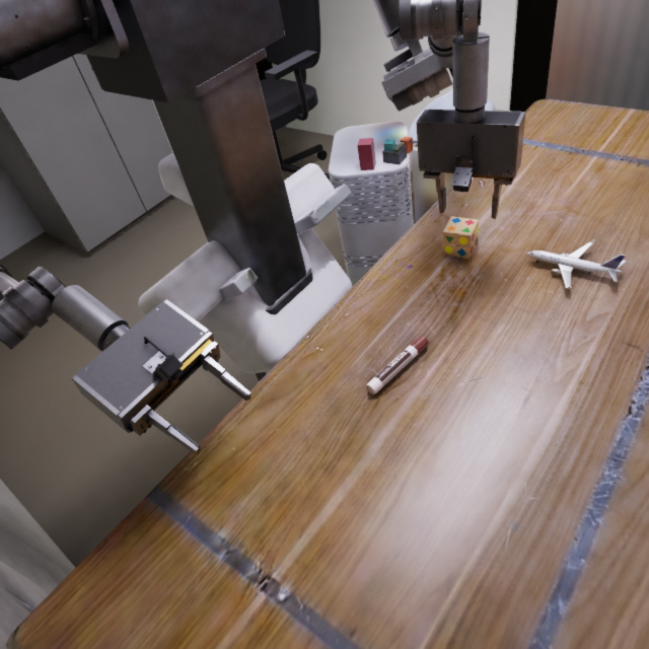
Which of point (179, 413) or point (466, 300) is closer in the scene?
point (466, 300)

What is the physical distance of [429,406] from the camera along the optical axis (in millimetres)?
737

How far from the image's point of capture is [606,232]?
3.042ft

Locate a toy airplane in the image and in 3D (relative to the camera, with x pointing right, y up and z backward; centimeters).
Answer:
[563, 260], at (39.0, 10.5, -86.5)

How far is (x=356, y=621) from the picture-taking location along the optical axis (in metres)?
0.562

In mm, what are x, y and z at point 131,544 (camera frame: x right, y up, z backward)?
(-243, -277, -668)

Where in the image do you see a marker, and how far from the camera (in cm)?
(405, 357), 78.2 cm

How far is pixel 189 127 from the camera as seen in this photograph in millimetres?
891

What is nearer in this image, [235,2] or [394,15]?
[235,2]

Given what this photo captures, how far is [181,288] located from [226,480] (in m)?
0.445

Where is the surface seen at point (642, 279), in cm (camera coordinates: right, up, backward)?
(50.1, 7.1, -83.6)

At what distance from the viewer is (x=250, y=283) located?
1.039 meters

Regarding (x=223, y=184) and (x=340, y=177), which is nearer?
(x=223, y=184)

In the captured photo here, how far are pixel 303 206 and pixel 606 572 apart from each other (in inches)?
36.05

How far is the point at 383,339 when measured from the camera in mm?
840

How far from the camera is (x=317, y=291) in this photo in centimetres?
122.6

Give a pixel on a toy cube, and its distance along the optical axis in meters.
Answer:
(454,242), 0.930 meters

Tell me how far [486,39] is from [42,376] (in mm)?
2129

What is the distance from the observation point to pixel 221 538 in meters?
0.652

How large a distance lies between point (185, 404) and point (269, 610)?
4.770ft
